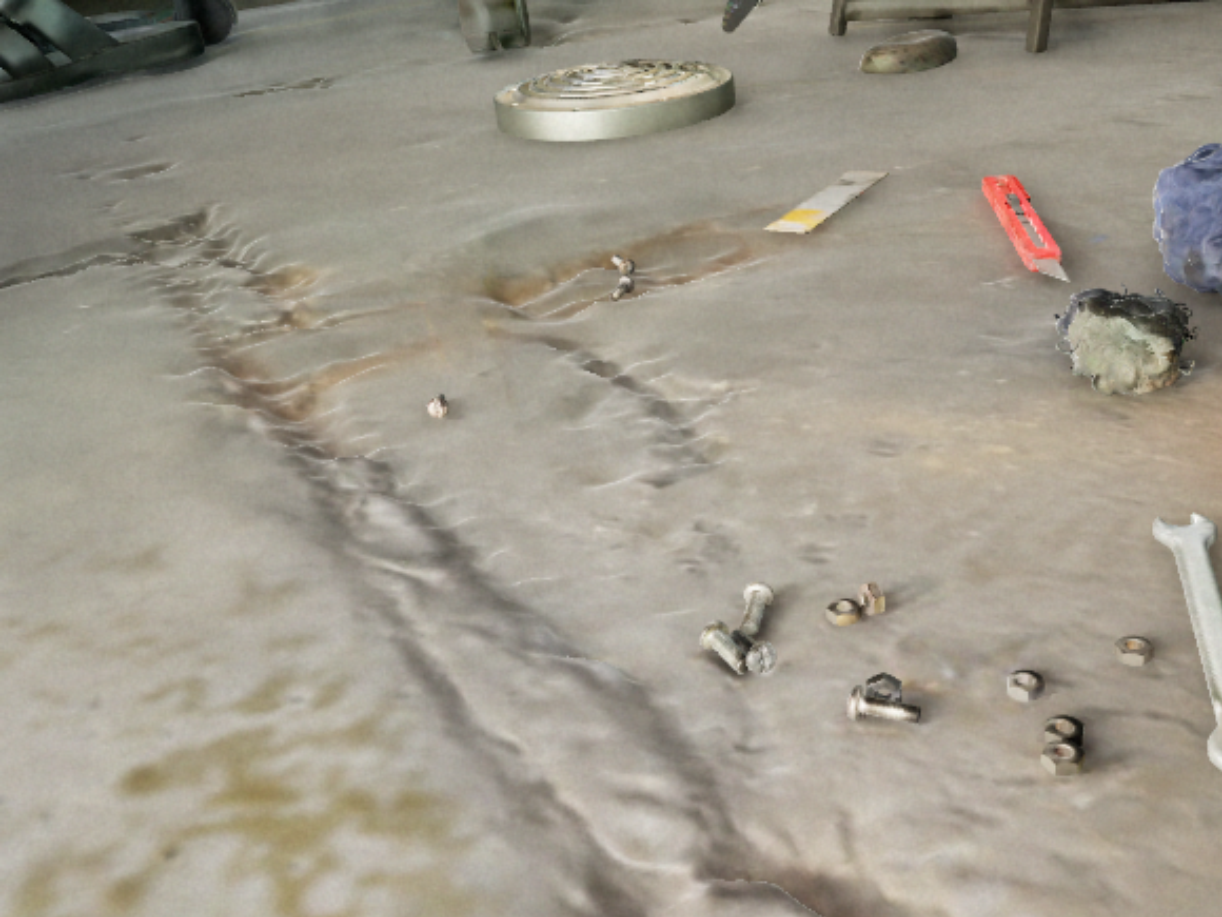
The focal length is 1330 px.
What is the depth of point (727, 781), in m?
0.255
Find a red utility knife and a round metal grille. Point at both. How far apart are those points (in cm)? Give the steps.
Red utility knife: at (1046, 251), depth ≈ 49.1 cm
Round metal grille: at (519, 114), depth ≈ 76.5 cm
Difference across the image ≈ 26.2 cm
Depth difference = 76.5 − 49.1 = 27.4 cm
Straight-line distance = √(difference across the image² + depth difference²) = √(26.2² + 27.4²) = 37.9 cm
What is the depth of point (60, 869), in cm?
24.6
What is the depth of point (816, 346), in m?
0.453
